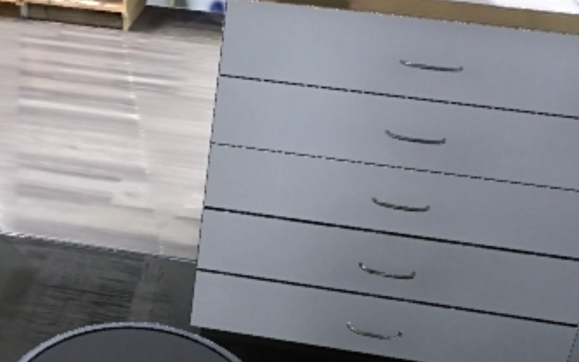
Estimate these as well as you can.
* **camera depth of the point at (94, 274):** 1.96 m.
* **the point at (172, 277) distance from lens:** 2.01 m.
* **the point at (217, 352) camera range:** 0.21 m.
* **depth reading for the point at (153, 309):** 1.87 m.
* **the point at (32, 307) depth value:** 1.79 m.
